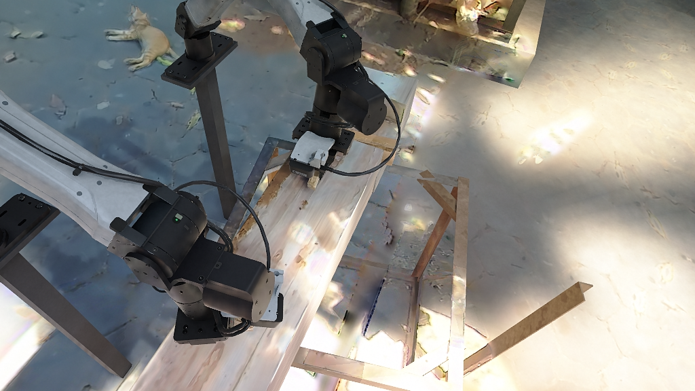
Which sits closer to the camera, the brown trestle at (313,358) or the spot at (353,125), in this frame? the spot at (353,125)
depth from camera for the orange cat at (152,45)
Answer in centimetres. 205.8cm
From this vantage point, how far off is the spot at (121,210) (centimetres)? 37.8cm
How far does the spot at (343,118) lie from the point of view of this shot (centimetres)? 66.7cm
Is it the case that the spot at (333,142) is closer to the camera than the spot at (98,340)? (yes/no) yes
What's the distance to the spot at (94,170) from the camera position (centimetres)? 36.9cm
How far from the orange cat at (152,45) is the spot at (94,170) (centimetres)? 197.9cm
How much distance separates the camera from the spot at (433,250) (centimetres)? 130.3cm
